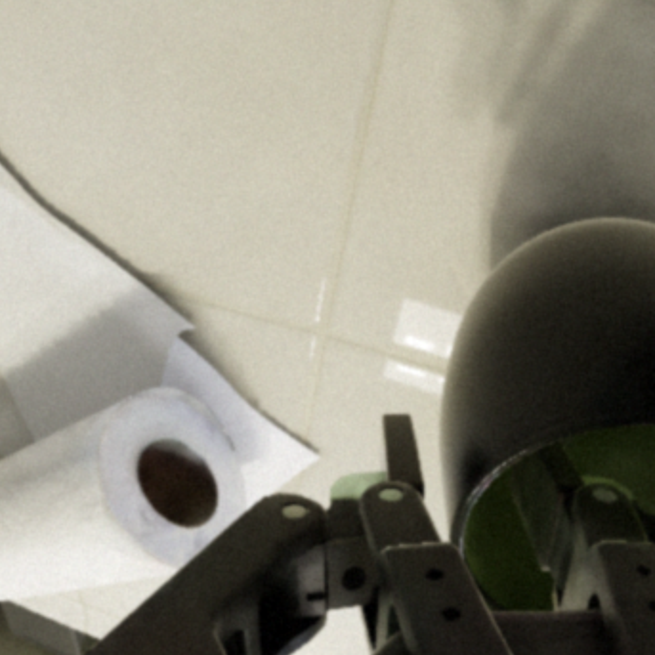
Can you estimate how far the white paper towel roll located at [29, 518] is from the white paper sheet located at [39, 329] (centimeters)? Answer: ~9.1 cm
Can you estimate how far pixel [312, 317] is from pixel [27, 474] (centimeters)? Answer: ~14.4 cm
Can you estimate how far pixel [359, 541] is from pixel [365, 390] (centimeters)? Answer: ~15.9 cm
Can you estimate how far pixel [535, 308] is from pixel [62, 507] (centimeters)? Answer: ~20.2 cm
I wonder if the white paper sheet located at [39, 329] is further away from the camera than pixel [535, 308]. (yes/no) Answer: yes
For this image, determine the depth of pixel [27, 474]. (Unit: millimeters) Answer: ~273 mm
